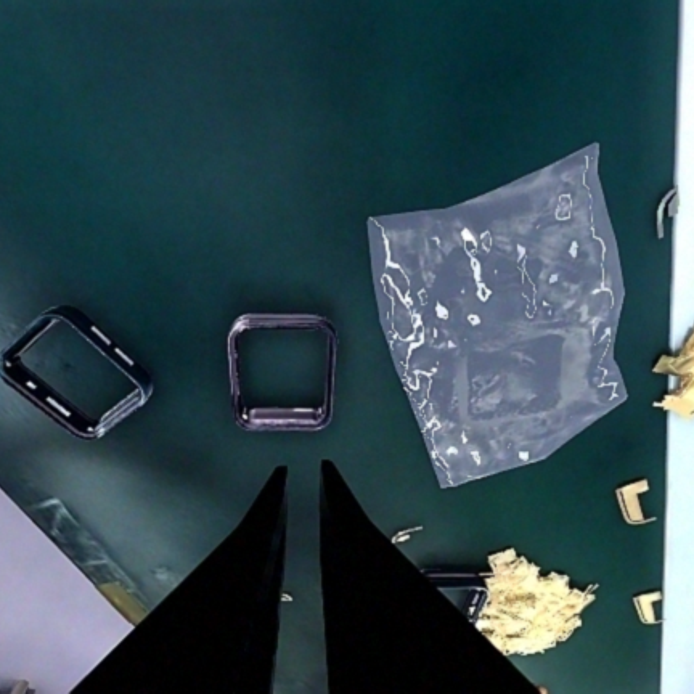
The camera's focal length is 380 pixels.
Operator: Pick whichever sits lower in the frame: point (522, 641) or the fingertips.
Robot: In the frame, point (522, 641) appears lower than the fingertips.
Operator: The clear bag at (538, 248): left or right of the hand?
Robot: To grasp the clear bag at (538, 248), the jaws have to slide right.
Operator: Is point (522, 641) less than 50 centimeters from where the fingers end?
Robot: Yep.
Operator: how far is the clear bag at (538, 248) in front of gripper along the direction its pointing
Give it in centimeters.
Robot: The axial distance from the jaws to the clear bag at (538, 248) is 5.6 centimeters.
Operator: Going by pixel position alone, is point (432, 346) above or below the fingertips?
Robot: In the 2D image, point (432, 346) is above the fingertips.
